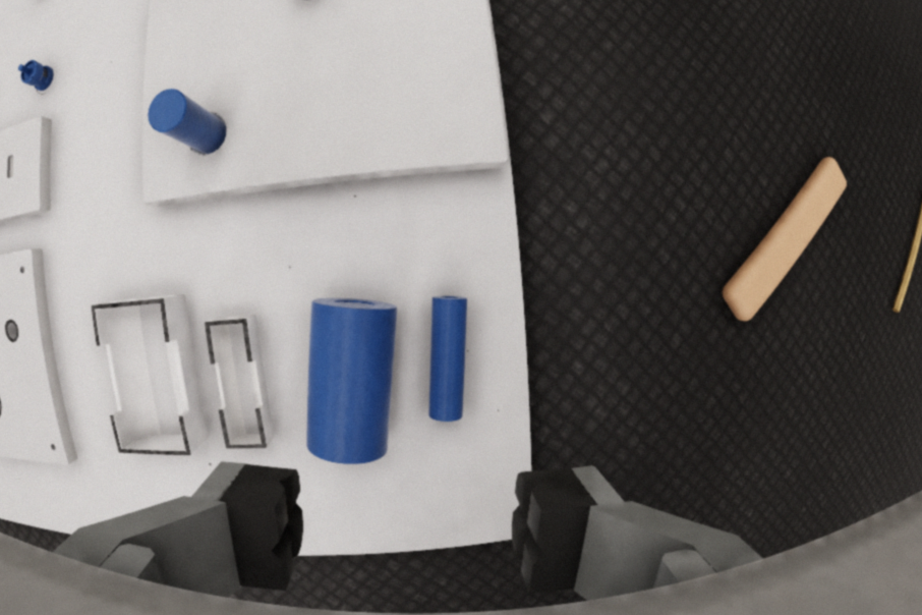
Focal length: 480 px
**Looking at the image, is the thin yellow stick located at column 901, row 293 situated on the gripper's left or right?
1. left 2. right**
2. right

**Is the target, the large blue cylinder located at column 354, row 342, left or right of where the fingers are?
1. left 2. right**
1. left

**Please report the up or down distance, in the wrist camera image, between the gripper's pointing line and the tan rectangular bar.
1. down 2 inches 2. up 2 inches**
2. up 2 inches

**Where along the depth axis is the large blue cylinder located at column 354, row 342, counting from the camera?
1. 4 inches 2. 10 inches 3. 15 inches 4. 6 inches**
4. 6 inches

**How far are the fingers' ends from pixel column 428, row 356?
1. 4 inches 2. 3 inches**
1. 4 inches

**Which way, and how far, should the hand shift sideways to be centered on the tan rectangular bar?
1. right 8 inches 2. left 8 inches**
1. right 8 inches

